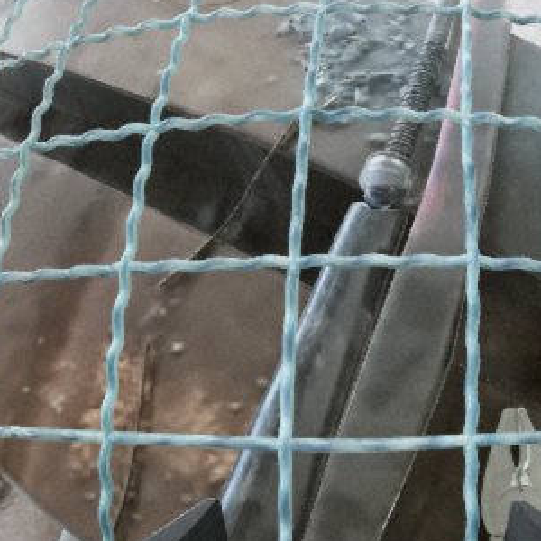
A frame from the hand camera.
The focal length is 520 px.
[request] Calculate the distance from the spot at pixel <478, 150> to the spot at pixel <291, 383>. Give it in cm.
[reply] 18.0
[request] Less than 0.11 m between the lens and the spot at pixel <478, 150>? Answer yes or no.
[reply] No.
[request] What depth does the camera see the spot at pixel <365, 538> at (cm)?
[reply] 16.9
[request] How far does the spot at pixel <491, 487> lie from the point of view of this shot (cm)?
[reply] 18.4
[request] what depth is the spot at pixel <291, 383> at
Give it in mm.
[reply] 110
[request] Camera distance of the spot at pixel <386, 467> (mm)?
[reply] 177
